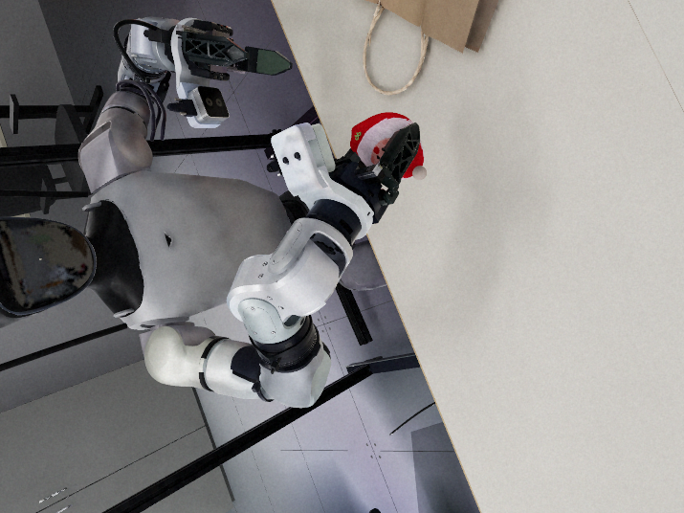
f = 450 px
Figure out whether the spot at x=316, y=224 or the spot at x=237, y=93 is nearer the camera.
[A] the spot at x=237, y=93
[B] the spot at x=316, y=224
B
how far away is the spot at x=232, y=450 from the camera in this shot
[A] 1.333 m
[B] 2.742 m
A
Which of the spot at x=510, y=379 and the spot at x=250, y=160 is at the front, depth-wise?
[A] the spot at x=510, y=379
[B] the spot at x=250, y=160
A
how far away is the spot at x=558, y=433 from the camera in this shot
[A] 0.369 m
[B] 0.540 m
B
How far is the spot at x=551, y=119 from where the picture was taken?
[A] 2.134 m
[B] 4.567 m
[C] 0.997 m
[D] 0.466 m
D
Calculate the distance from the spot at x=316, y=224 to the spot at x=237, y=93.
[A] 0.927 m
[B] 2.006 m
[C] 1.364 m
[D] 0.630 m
B
